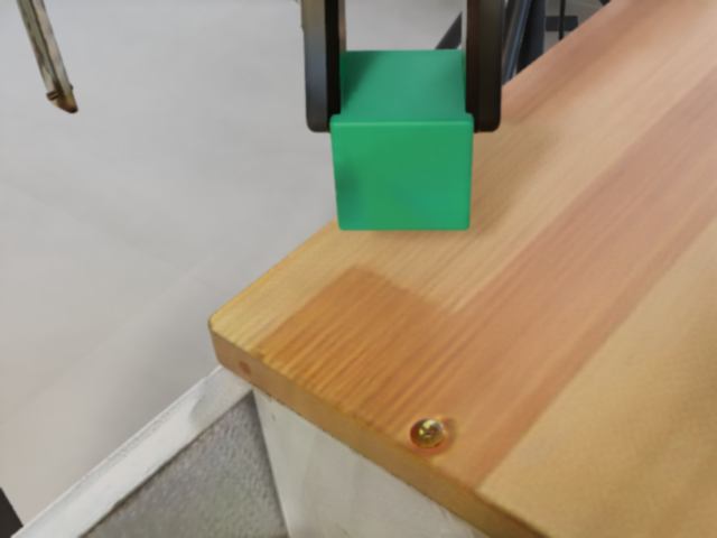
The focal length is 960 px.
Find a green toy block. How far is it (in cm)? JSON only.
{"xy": [388, 110], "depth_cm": 19.7}
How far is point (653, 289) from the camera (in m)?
0.22
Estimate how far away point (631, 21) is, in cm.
30.6
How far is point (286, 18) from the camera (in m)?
1.57
